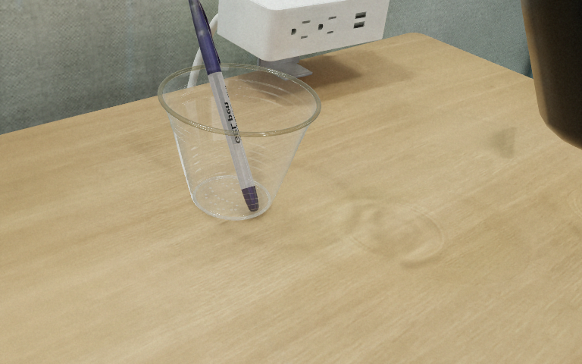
Could you estimate how much farther the purple capped pen at (200, 22) is from the camera than the spot at (214, 302)?
~67 millimeters

Compare the spot at (427, 260) with the spot at (292, 33): which one is closer to the camera?
The spot at (427, 260)

Report the depth difference of the spot at (64, 97) with respect to the spot at (449, 266).
~196 millimeters

How far is the spot at (397, 89) from me, looking through this camera?
~624 millimeters

how far apart the spot at (141, 10) and the purple capped pen at (200, 22)
~221 millimeters

distance camera the spot at (141, 10)
~618 millimeters

